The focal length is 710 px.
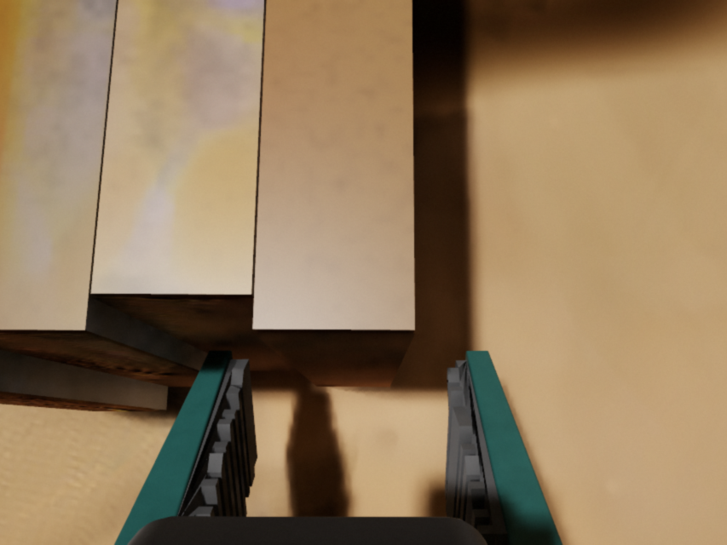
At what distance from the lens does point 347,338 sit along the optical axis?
8.7 centimetres

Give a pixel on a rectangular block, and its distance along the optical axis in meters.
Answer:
(312, 147), 0.087 meters

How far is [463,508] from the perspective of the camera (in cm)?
10.5

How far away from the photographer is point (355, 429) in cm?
18.2

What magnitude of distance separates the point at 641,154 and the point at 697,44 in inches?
1.54

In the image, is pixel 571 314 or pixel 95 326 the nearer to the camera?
pixel 95 326

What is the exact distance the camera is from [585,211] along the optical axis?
194mm

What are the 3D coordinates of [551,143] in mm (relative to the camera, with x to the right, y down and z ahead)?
(53, -36, 198)

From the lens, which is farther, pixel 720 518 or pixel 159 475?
pixel 720 518

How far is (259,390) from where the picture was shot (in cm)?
18.4

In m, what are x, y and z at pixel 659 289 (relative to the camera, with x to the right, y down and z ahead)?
(0.079, 0.005, 0.189)

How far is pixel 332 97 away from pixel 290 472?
11.7 centimetres

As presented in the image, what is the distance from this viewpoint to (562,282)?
189 millimetres

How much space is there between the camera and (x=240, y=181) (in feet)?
0.28

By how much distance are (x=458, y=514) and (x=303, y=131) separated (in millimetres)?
64

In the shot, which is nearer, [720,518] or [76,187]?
[76,187]

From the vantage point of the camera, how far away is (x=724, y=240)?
19.2 centimetres
